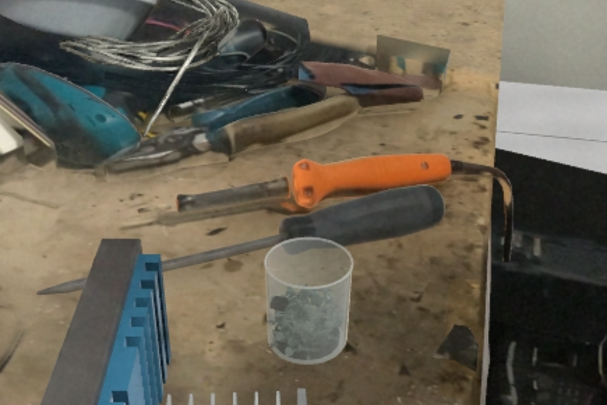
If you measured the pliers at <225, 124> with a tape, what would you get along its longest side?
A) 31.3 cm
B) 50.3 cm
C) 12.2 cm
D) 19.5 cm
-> D) 19.5 cm
